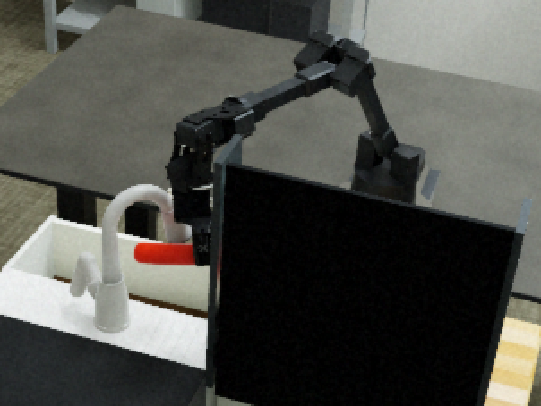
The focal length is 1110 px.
[request] Depth comparison between the spot at (94, 86) and the spot at (335, 251): which is farther?
[reply] the spot at (94, 86)
[request] Is the spot at (296, 199) nearer to the point the photo was taken from than the spot at (133, 129)?
[reply] yes
[request] Can you tell how far the spot at (137, 215) is from the camera?
[reply] roughly 2.63 m
[request] Check which of the spot at (24, 342) and the spot at (348, 124) is farther from the camera.
[reply] the spot at (348, 124)
